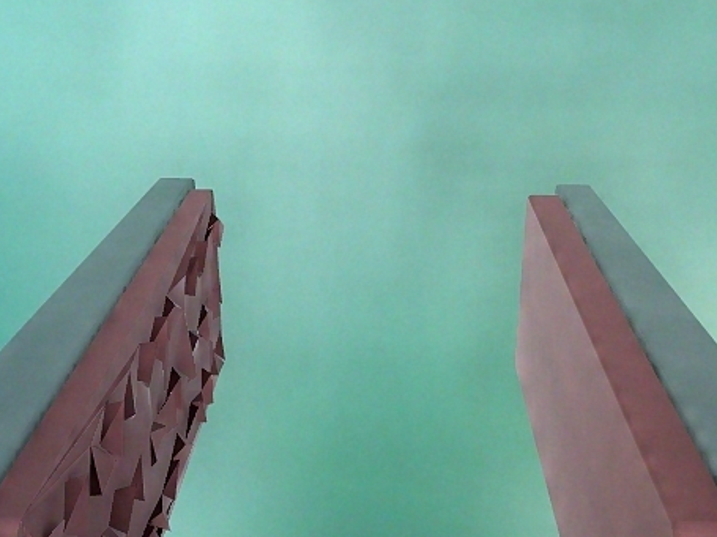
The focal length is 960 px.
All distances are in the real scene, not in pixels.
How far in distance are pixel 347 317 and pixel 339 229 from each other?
14 mm

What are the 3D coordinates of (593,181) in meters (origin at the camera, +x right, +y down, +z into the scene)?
(0.033, -0.012, 0.134)

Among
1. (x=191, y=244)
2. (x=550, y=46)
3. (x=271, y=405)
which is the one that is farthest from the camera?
(x=271, y=405)

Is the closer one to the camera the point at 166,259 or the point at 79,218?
the point at 166,259

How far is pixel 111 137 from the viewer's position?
134 millimetres

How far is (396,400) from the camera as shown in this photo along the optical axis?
5.82 inches

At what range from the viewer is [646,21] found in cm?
12.5

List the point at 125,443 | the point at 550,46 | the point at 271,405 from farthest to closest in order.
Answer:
1. the point at 271,405
2. the point at 550,46
3. the point at 125,443

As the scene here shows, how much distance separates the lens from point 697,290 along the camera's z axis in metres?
0.14

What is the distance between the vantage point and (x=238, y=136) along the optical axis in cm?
13.3

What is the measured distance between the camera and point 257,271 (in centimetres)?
14.0

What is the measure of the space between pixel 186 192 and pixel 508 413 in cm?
7.4

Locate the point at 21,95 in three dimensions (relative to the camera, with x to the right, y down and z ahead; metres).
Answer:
(-0.045, -0.023, 0.132)

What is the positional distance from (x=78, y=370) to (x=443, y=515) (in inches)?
4.19

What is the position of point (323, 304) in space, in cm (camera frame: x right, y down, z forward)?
(-0.5, 0.5, 14.2)

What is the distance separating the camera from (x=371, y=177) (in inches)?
5.30

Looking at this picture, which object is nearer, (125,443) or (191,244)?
(125,443)

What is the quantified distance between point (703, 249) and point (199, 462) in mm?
84

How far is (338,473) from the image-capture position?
15.3cm

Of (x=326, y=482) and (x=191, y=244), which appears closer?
(x=191, y=244)

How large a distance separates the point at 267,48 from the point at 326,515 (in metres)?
0.07

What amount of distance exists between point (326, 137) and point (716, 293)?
61mm

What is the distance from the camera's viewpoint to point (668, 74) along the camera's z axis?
0.13 meters
